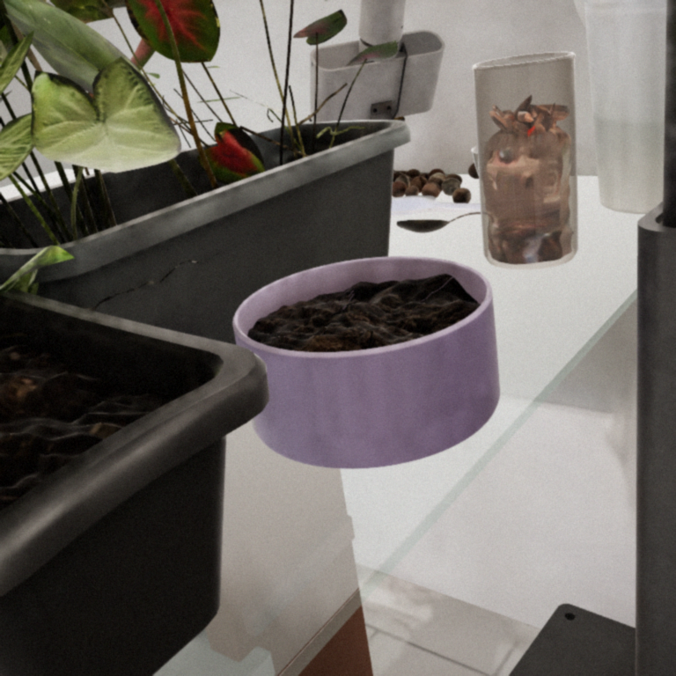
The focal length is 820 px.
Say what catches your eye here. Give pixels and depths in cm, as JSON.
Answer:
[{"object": "tall glass container", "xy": [537, 104], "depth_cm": 64.2}, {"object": "spoon", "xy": [416, 225], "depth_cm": 86.9}, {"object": "long grey planter", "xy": [243, 205], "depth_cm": 56.7}, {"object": "soil", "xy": [364, 290], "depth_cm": 56.1}]

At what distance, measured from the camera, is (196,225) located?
1.757ft

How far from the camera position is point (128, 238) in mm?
494

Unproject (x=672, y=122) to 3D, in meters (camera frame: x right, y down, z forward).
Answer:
(0.144, -0.093, 0.352)

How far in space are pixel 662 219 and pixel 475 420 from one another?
0.149 meters

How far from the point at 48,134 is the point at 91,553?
20.6cm

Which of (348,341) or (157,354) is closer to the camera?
(157,354)

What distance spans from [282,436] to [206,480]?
14.4 centimetres

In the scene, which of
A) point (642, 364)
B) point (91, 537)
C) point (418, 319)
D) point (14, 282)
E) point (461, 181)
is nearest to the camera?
point (91, 537)

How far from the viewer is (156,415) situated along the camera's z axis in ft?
0.943

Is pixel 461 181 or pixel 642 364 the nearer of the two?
pixel 642 364

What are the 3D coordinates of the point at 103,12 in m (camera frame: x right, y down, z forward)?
(-0.213, -0.295, 0.741)

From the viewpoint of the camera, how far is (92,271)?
493mm

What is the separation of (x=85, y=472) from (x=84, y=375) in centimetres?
15.1

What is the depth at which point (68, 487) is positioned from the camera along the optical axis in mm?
255

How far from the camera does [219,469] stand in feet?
1.075

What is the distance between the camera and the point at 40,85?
40.7cm

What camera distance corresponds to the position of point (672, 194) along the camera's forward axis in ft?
1.191
